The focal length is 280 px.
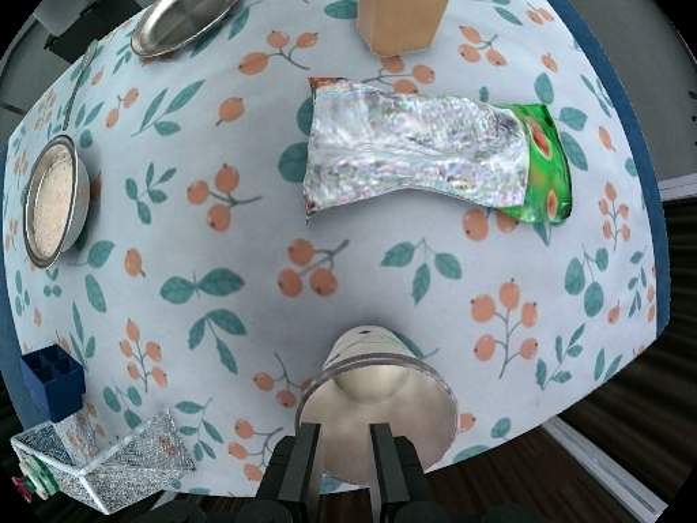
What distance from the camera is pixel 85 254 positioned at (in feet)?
0.618

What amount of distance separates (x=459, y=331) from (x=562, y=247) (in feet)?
0.382

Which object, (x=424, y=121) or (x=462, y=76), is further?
(x=462, y=76)

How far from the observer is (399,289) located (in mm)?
186

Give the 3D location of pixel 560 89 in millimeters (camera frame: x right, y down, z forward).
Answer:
(207, -168, 177)

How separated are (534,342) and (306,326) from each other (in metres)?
0.183

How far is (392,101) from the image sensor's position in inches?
5.63

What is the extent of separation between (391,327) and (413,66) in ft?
0.669

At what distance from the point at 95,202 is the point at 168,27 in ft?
0.662

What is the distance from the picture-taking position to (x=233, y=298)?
188mm

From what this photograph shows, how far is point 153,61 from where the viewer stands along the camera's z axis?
18.1 cm

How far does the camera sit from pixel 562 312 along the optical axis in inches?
7.28

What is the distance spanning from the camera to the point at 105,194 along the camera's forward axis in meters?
0.186

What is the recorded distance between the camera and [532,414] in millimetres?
187

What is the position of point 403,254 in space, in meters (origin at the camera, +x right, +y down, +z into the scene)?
(0.037, -0.005, 0.185)

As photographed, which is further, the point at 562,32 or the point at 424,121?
the point at 562,32
